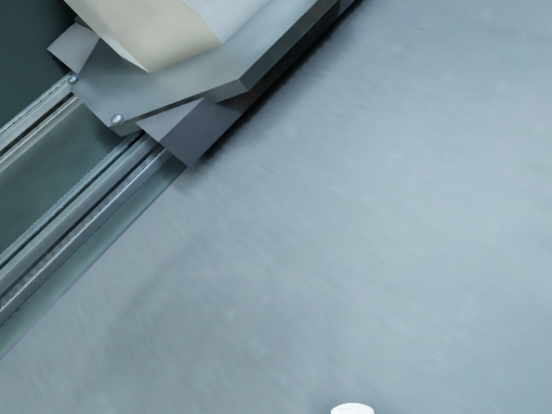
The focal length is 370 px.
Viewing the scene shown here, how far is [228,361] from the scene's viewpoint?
160 mm

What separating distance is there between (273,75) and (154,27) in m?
0.07

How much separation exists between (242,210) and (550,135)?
145mm

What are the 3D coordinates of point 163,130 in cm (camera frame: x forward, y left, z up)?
(20.5, 5.5, 4.1)

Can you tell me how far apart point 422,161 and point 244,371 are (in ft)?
0.36

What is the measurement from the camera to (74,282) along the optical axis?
0.772ft

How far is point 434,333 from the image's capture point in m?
0.12

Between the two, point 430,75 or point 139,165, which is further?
point 139,165

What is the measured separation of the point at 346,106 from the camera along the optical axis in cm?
19.5

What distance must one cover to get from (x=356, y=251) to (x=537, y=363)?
0.234ft

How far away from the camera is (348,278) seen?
0.486 feet

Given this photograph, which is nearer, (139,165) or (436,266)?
(436,266)

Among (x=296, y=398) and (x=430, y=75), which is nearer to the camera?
(x=296, y=398)

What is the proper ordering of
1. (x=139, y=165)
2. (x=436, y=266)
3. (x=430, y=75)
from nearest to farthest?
(x=436, y=266) < (x=430, y=75) < (x=139, y=165)

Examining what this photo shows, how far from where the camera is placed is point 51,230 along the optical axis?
0.24 metres

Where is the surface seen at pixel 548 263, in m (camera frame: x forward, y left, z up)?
(0.111, -0.091, -0.019)

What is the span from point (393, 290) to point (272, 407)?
0.188ft

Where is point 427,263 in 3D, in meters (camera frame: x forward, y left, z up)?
(0.133, -0.057, -0.021)

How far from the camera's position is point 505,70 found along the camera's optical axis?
153mm

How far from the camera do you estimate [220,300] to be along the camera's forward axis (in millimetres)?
176

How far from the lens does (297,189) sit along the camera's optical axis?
18.4 centimetres

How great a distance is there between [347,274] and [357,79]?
0.11 m

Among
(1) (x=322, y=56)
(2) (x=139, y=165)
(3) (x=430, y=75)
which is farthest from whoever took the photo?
(2) (x=139, y=165)
